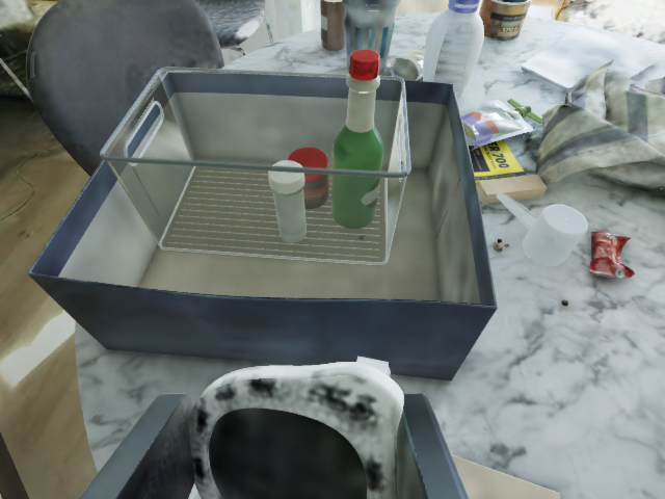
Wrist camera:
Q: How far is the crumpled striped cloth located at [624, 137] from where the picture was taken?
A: 42.8 cm.
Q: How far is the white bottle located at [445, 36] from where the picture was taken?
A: 52.2 cm.
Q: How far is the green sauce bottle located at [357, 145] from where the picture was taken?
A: 34.4 cm.
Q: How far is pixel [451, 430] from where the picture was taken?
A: 30.6 cm.
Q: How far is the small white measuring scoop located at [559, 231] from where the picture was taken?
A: 37.0 cm.
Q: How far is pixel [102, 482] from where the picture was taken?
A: 5.8 cm.
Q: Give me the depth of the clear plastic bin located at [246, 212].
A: 35.0 cm.
